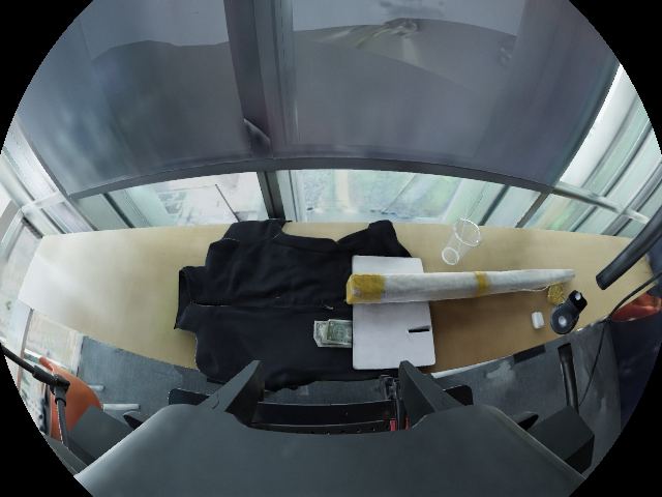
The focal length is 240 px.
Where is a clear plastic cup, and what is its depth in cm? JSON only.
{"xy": [448, 253], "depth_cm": 62.8}
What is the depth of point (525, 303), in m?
0.57
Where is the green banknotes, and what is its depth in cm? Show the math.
Location: (335, 338)
Endpoints: (314, 332), (351, 333)
Span in pixels = √((351 - 314)² + (333 - 332)²) = 37 px
Physical span ≈ 8.5 cm
Distance = focal length × physical span / span in pixels = 240 × 8.5 / 37 = 55.1 cm
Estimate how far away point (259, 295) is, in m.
0.57
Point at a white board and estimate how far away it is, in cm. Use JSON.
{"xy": [380, 333], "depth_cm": 52.1}
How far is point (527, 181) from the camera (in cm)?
58.9
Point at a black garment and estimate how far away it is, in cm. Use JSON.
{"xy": [264, 308], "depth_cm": 55.6}
